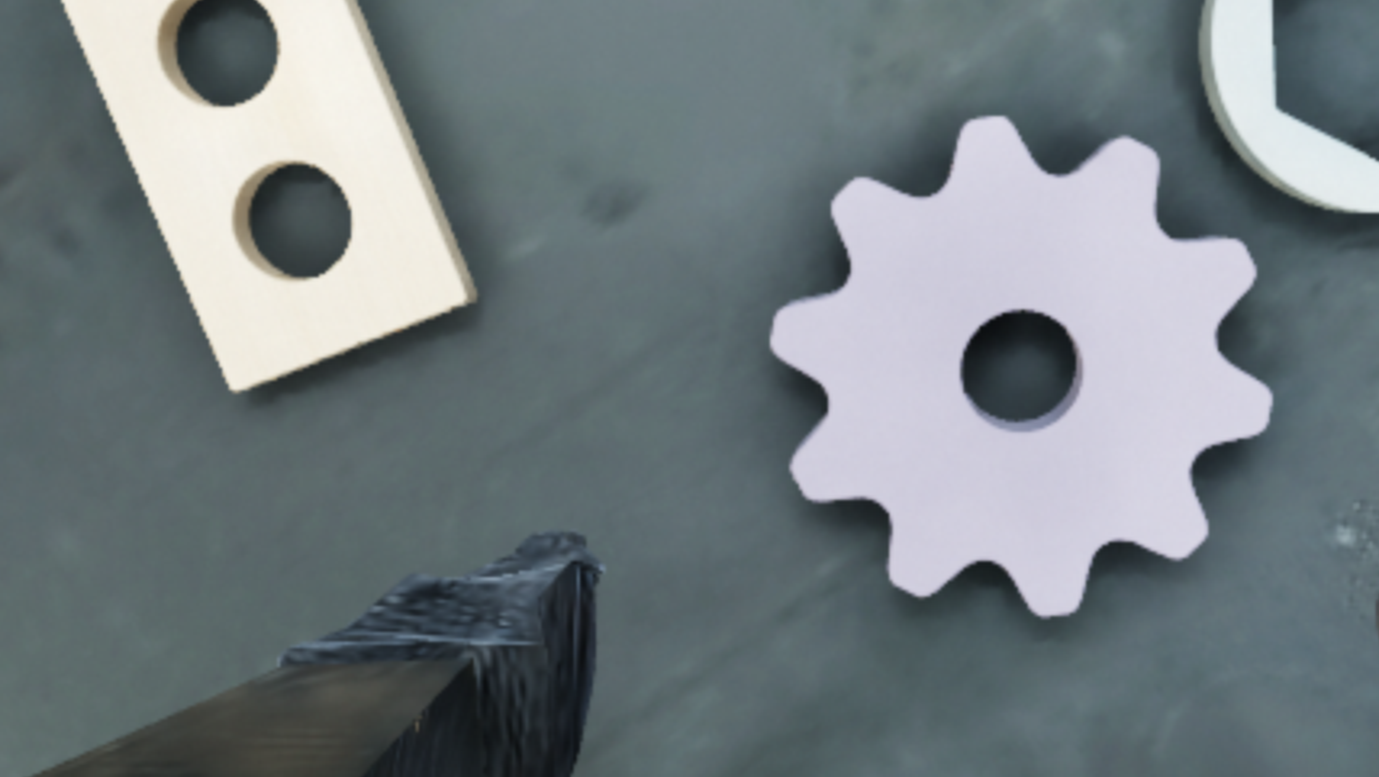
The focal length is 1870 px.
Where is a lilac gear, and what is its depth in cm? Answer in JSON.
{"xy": [993, 478], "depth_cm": 20.3}
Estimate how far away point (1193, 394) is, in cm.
20.2
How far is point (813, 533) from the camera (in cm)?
21.4
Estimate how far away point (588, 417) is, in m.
0.213
